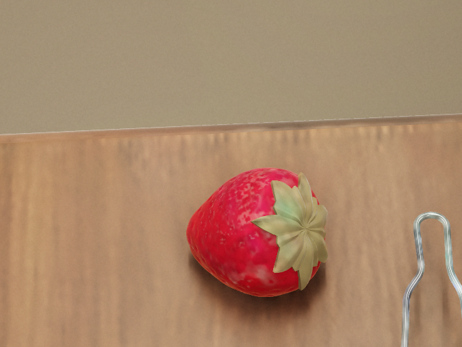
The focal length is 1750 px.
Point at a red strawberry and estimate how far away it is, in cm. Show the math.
Position in the image: (240, 233)
Edge pixels: (219, 281), (309, 186)
Size in the image = sqrt((309 - 219)**2 + (281 - 186)**2) = 131 px
Real size ~ 4.1 cm
Distance from the camera = focal length * real size / size in the image = 1750 * 4.1 / 131 = 54.8 cm
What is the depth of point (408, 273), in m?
0.566
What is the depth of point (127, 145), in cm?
60.8
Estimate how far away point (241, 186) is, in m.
0.542
